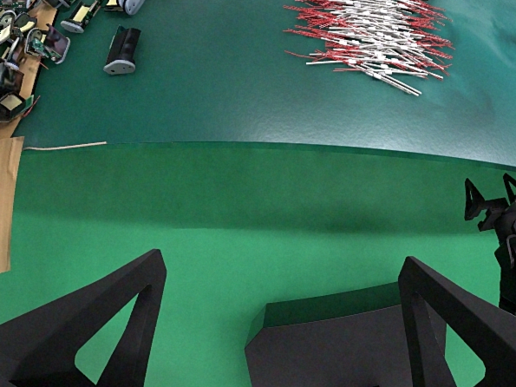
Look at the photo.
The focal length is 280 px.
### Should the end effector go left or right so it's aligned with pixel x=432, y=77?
The answer is right.

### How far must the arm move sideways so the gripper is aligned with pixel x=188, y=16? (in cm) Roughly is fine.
10 cm left or so.

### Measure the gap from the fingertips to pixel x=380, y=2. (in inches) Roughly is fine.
Approximately 11 in.

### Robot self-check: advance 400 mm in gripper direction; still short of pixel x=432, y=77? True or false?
false

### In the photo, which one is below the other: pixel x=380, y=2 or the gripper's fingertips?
In the photo, the gripper's fingertips are below pixel x=380, y=2.

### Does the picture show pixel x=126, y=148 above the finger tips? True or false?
True.

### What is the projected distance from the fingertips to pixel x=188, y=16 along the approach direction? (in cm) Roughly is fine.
Around 21 cm to go.

